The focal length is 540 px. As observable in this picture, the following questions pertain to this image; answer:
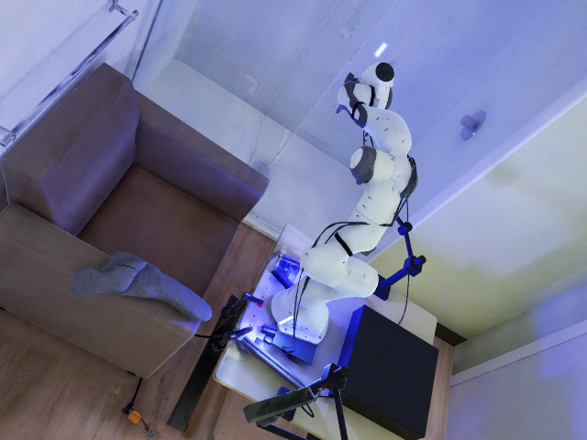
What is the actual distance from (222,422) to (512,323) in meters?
1.626

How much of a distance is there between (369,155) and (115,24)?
101.8cm

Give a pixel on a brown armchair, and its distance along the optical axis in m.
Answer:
(86, 171), 1.797 m

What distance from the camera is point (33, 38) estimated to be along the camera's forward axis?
132.7cm

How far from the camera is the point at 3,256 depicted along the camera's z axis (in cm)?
174.0

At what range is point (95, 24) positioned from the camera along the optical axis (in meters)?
1.688

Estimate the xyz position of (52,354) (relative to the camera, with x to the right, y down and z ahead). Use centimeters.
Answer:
(-96.2, 53.8, 219.3)

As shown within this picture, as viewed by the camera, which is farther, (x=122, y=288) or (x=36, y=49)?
(x=122, y=288)

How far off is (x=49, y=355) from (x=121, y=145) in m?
0.900

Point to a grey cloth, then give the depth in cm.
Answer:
(114, 279), 163.7 cm

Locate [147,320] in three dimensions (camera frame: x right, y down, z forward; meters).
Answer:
(-0.476, 0.327, 1.773)

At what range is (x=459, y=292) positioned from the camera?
288.2 cm

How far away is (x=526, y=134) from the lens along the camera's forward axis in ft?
6.881

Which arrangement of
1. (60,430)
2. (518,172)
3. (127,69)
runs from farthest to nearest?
(127,69) → (518,172) → (60,430)

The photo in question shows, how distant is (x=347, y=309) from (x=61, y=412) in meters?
1.166

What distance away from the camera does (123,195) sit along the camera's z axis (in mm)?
2170

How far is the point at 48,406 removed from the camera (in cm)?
209.3

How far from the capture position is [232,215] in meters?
2.339

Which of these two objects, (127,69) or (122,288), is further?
(127,69)
